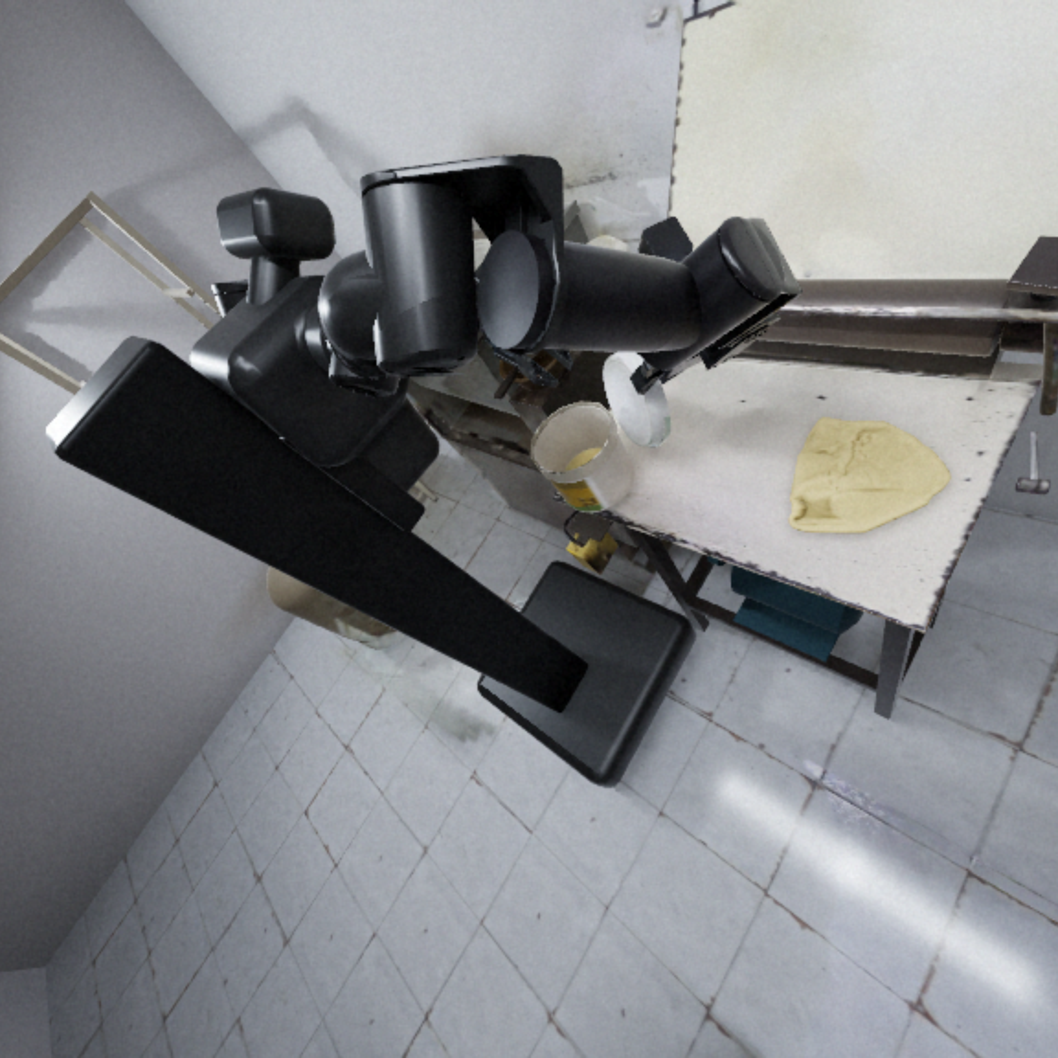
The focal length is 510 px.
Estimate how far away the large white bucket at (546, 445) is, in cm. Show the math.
Real span ~ 20.1 cm
Edges: (553, 414), (621, 499)
Apparent span = sqrt((621 - 553)**2 + (499 - 414)**2) = 109 px
Depth = focal length * real span / apparent span = 510 * 20.1 / 109 = 94.0 cm
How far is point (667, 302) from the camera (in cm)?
40.7
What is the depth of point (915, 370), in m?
0.78
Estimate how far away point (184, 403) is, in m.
0.66
